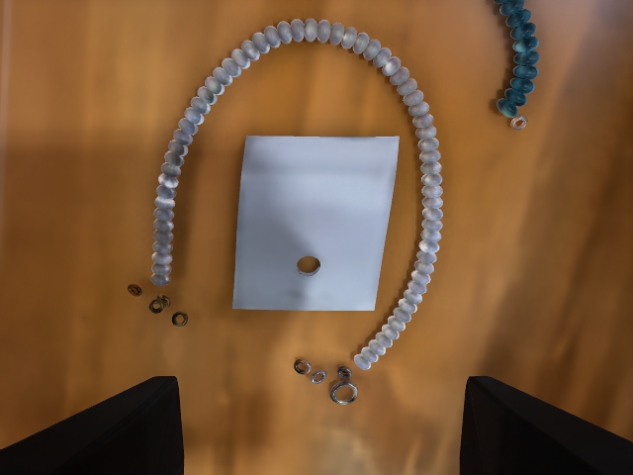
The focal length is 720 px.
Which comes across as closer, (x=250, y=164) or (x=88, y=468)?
(x=88, y=468)

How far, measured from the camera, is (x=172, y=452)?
0.082m

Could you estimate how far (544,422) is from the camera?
0.062m

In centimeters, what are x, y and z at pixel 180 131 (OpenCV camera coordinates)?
(-2.6, -2.0, 13.5)

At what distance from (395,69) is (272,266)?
4.5 centimetres

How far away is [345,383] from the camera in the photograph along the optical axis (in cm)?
15.5

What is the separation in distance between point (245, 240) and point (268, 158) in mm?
17

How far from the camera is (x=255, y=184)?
13.7 centimetres

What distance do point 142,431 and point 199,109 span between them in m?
0.077

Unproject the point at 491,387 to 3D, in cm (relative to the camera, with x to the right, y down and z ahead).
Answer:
(1.9, 1.6, 7.7)

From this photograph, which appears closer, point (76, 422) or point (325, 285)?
point (76, 422)

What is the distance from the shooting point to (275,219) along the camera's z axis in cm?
14.0

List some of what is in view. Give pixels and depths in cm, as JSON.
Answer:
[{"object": "white tag", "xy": [331, 213], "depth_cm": 13.9}, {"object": "teal bead bracelet", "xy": [530, 71], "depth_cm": 13.0}]

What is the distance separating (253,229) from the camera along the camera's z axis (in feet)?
0.462

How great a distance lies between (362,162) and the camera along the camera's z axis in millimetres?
136

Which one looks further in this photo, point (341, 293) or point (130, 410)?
point (341, 293)

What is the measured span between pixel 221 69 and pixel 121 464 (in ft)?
0.281

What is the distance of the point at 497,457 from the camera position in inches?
2.79
